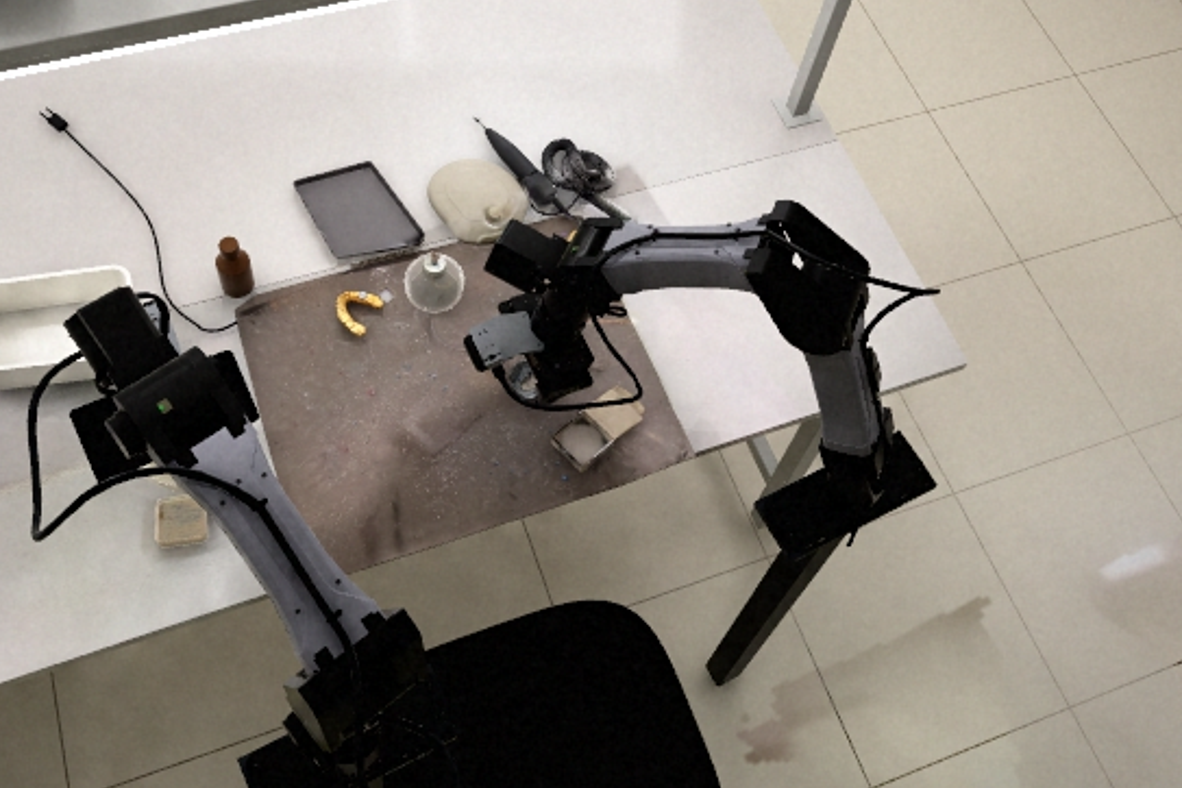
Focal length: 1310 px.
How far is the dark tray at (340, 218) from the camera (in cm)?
171.5
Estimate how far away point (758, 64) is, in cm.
189.6
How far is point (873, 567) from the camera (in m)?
2.34
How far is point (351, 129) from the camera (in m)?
1.75
